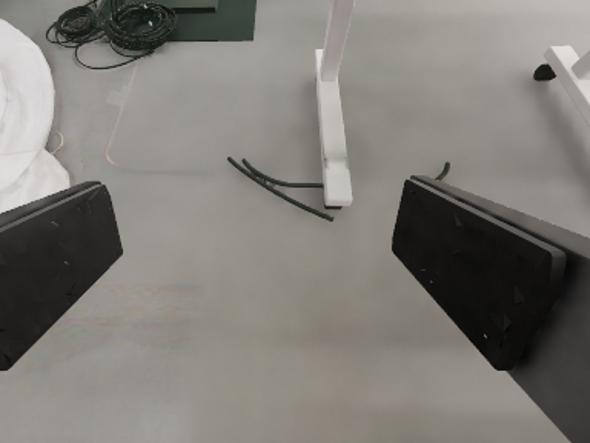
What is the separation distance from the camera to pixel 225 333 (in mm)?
547

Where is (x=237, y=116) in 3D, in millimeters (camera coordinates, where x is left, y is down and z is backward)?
(189, -330, -811)

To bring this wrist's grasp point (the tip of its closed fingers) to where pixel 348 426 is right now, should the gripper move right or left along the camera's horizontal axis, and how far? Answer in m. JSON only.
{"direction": "right", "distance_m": 0.105}

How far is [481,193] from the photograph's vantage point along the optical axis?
75.1 centimetres

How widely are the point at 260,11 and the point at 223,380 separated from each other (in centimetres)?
128.8

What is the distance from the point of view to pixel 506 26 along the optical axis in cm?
108.0

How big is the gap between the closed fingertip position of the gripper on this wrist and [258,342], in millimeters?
534

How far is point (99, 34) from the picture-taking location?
0.941 meters

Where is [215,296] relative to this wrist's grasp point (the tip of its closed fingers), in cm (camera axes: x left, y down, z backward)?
(17.0, 16.9, -49.5)

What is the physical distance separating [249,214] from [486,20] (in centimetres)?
118.1

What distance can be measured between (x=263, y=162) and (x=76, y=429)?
0.710 m

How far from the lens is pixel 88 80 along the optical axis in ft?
2.746

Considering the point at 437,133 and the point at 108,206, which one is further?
the point at 437,133

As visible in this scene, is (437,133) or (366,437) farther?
(437,133)

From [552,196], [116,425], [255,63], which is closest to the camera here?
[116,425]

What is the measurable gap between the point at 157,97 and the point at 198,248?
56.4 centimetres

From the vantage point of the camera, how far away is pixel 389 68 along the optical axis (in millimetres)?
946

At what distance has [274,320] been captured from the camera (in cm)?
56.7

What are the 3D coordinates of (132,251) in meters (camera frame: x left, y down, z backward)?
(0.402, 0.073, -0.601)

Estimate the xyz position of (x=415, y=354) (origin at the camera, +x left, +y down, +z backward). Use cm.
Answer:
(-23.5, 26.8, -56.8)

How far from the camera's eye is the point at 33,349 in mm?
492

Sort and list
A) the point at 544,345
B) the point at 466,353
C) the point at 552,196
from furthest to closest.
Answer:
the point at 552,196
the point at 466,353
the point at 544,345

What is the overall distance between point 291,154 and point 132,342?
60.6cm

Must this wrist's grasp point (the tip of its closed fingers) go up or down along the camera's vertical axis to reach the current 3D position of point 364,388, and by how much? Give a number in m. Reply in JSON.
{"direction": "down", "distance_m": 0.323}

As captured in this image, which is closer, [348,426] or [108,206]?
[108,206]

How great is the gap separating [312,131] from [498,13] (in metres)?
0.941

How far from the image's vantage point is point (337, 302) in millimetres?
597
